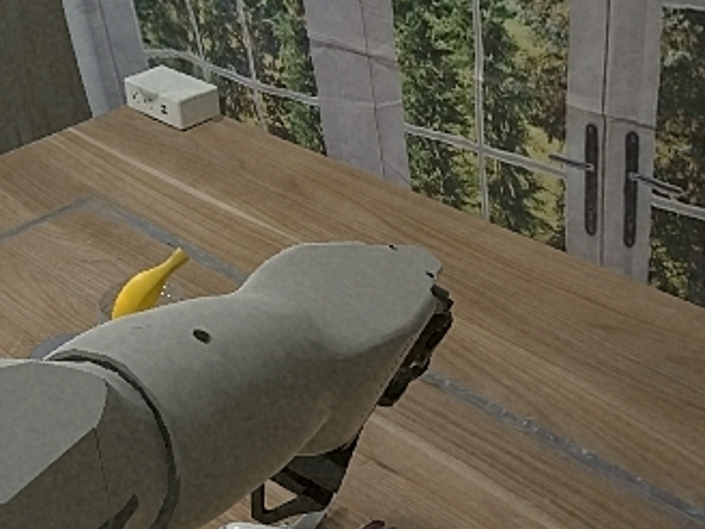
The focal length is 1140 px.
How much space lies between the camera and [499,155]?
1.305 metres

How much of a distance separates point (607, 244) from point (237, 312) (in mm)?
764

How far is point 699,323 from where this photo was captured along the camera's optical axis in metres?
1.163

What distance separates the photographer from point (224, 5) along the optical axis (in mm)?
1550

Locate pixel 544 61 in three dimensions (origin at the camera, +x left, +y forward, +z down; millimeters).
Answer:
(-195, 1207, -206)

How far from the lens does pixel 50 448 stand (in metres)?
0.390

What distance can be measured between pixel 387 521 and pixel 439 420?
5.47 inches

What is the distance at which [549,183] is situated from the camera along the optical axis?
127.1cm

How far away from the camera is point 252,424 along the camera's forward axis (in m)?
0.512

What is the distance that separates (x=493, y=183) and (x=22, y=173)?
0.658 meters

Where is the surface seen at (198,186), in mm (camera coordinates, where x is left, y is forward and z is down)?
(201, 1491, -102)

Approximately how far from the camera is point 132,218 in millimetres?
1428

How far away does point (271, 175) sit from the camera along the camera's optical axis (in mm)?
1503

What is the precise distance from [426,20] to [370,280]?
26.94 inches
